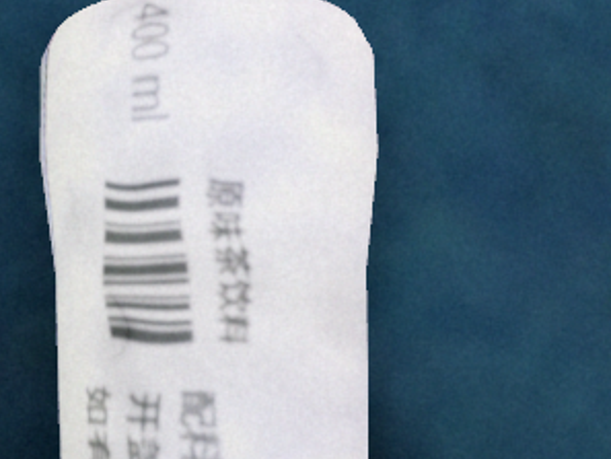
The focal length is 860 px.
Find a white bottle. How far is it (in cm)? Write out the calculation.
Position in the image: (260, 163)
Edge pixels: (57, 363), (368, 361)
Apparent size = √((368 - 57)² + (363 - 361)²) = 311 px
Real size ≈ 5.3 cm
Depth = focal length · real size / apparent size = 860 · 5.3 / 311 = 14.7 cm
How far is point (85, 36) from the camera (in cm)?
14.4
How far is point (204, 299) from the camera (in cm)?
13.4
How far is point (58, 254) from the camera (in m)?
0.15
